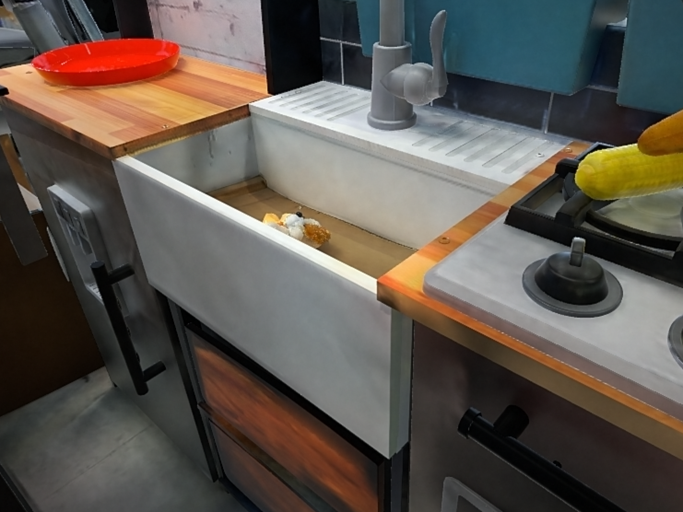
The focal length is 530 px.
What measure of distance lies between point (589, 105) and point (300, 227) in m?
0.276

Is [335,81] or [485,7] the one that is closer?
[485,7]

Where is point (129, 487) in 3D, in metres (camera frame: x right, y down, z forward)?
(-0.328, 0.360, 0.847)

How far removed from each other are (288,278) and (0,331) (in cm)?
72.9

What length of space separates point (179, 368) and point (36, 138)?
0.333m

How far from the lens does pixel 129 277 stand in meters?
0.658

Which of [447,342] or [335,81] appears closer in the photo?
[447,342]

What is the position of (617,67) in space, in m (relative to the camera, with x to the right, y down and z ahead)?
(0.225, -0.154, 0.423)

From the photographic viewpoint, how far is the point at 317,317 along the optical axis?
0.381 meters

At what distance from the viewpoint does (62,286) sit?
923 mm

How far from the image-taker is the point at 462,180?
0.439m

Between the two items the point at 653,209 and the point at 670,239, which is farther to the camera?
the point at 653,209

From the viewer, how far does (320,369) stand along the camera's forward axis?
41.1 cm

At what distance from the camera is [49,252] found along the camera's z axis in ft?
2.869

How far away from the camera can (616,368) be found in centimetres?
23.0

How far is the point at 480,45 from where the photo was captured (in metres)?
0.461

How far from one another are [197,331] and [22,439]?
0.547 metres
